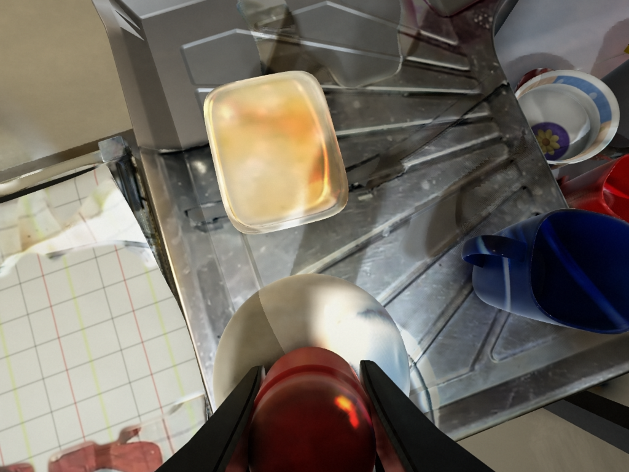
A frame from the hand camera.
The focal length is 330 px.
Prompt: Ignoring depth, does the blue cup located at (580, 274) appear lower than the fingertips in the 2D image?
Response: No.

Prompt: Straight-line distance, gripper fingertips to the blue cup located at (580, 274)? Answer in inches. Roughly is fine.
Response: 12 inches.

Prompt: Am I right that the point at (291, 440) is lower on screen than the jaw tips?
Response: Yes.

